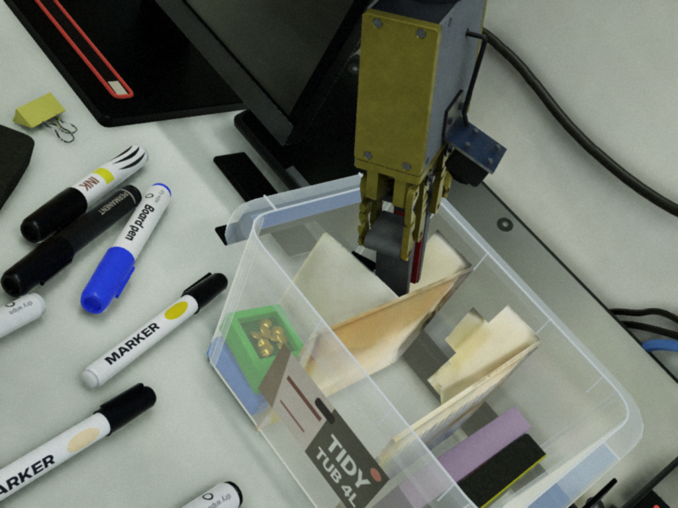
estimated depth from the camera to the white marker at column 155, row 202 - 60.5 centimetres
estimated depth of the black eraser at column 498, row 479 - 50.7 centimetres
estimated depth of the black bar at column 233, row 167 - 69.2 centimetres
